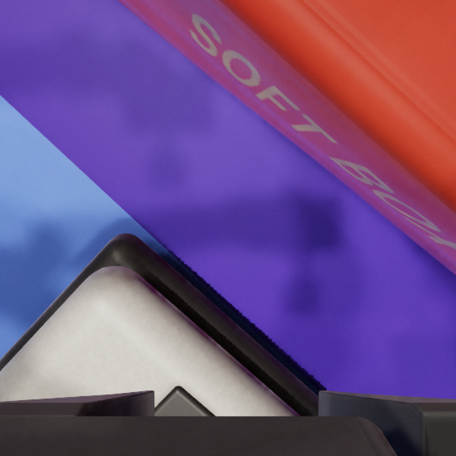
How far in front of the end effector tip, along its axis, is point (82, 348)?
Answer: 347 millimetres
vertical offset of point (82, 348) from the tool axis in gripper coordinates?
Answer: 97 millimetres down
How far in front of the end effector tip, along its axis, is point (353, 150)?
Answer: 155 millimetres
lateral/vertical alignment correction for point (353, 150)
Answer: 79 millimetres right, then 90 millimetres up
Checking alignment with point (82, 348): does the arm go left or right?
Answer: left
